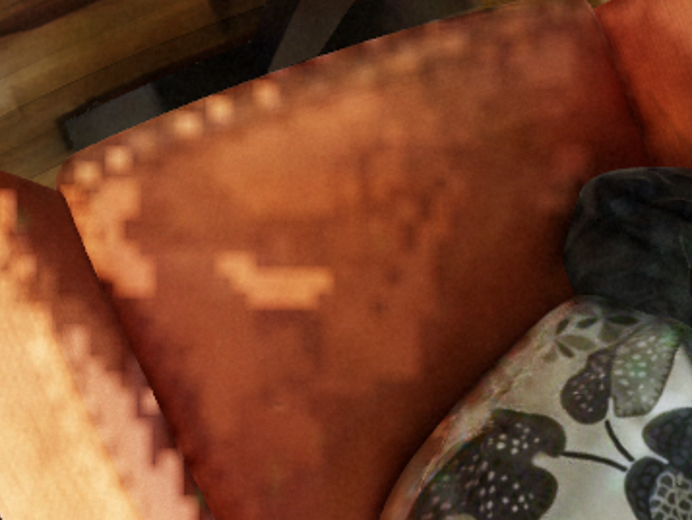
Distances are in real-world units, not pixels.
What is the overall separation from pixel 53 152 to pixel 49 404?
0.745 meters

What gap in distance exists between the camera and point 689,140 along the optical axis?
61.5 centimetres

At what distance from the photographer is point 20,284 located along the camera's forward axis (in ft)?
1.122

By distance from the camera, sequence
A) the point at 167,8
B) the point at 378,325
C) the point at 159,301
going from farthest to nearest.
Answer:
the point at 167,8
the point at 378,325
the point at 159,301

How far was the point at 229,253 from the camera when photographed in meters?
0.564

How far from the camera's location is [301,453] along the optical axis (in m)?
0.576

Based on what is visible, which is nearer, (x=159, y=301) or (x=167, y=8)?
(x=159, y=301)

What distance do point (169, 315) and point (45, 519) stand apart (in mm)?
236

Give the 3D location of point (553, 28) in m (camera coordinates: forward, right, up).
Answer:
(0.641, 0.201, 0.235)

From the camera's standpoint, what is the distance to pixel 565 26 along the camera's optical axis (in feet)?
2.116

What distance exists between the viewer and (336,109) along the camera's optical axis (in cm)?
58.8

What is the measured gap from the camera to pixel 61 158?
38.84 inches

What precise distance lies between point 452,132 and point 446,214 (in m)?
0.075

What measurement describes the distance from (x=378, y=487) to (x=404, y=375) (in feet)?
0.343

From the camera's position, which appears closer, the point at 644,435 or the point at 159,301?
the point at 644,435

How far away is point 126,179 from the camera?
0.548m

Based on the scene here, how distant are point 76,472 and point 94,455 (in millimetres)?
14

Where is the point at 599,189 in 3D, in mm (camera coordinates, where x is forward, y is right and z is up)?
(557, 214, 64)

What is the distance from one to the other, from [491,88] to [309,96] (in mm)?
170

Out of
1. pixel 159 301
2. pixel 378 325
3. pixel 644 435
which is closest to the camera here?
pixel 644 435

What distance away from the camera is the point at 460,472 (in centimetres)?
47.7

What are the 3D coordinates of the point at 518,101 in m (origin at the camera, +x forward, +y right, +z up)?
(0.625, 0.160, 0.152)

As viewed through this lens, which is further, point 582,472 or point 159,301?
point 159,301
